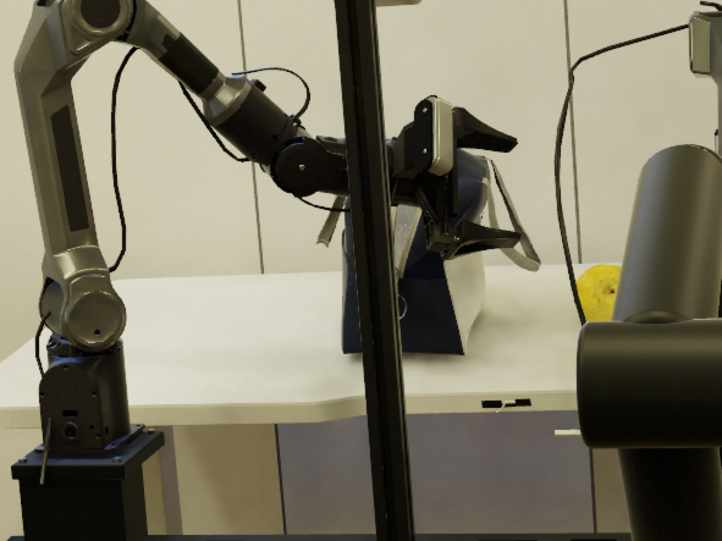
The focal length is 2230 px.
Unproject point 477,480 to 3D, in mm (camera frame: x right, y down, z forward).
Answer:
(149, 270, 2864)

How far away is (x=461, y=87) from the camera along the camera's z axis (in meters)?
2.755

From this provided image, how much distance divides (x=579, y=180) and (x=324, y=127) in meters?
0.329

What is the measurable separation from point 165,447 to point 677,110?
2.431 ft

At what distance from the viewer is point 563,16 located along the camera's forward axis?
270.5 cm

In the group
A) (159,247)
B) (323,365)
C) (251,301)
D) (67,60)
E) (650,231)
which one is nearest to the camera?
(650,231)

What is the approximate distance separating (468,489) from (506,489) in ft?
0.163

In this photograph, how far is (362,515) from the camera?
2913 millimetres

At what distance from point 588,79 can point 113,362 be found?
0.876 metres

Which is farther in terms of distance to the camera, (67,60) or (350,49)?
(67,60)

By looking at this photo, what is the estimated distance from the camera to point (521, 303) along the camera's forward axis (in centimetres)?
258.1

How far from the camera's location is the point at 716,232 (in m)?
1.212

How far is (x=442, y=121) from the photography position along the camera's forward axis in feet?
6.958

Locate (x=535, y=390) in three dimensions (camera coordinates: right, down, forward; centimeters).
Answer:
(17.4, 12.0, 222.2)

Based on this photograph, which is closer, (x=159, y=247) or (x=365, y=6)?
(x=365, y=6)

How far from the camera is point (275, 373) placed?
235.5 centimetres

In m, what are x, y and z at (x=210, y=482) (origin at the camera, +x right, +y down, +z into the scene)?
(-0.199, 0.282, 2.950)

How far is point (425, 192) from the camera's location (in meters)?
2.161

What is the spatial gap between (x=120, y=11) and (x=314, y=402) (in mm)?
462

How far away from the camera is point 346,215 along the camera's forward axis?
93.03 inches

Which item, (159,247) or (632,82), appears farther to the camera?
(159,247)

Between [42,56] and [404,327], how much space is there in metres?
0.531

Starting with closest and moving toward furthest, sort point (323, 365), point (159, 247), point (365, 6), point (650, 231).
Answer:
1. point (650, 231)
2. point (365, 6)
3. point (323, 365)
4. point (159, 247)
